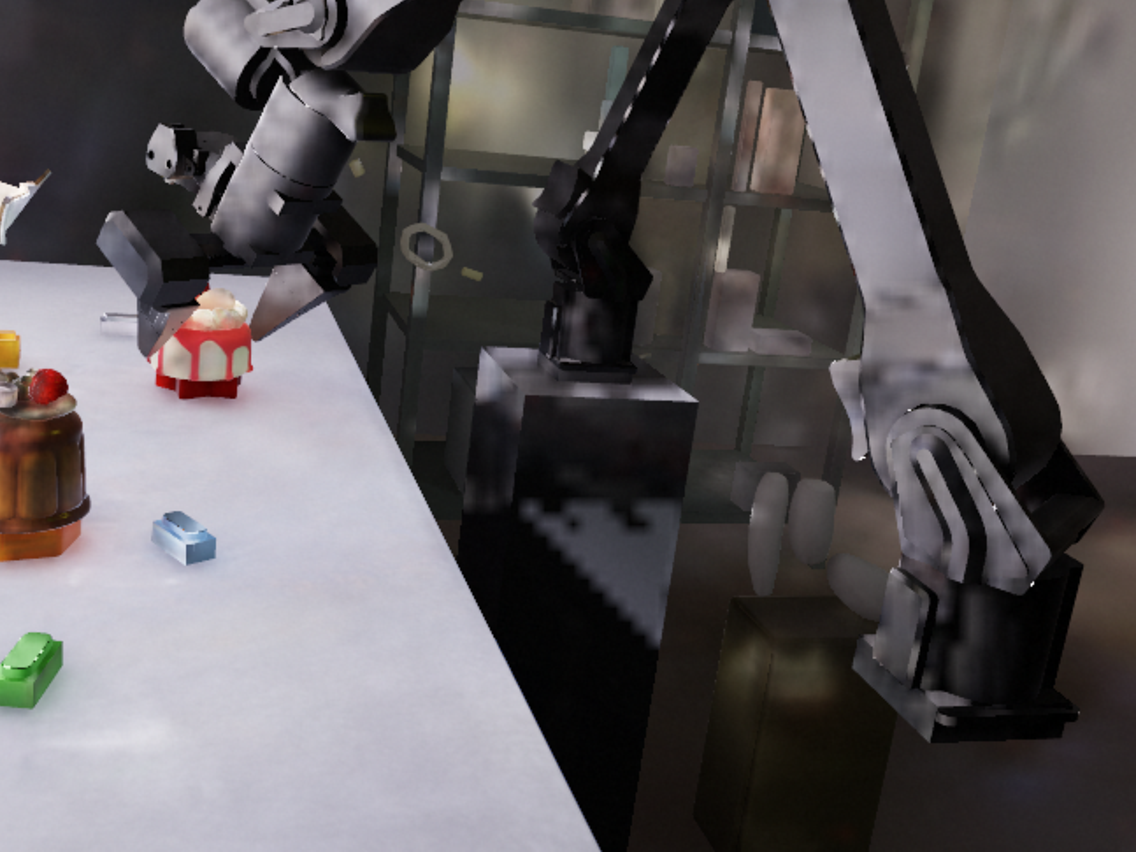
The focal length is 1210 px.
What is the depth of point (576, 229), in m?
0.909
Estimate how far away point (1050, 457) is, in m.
0.502
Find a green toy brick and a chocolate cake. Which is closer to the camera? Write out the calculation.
Green toy brick: pixel (13, 684), depth ≈ 42.4 cm
Chocolate cake: pixel (11, 473), depth ≈ 52.1 cm
Compare the depths: 42.4 < 52.1
Answer: green toy brick
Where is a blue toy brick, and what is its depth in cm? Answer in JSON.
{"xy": [178, 527], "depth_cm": 55.8}
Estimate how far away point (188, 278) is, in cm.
69.5
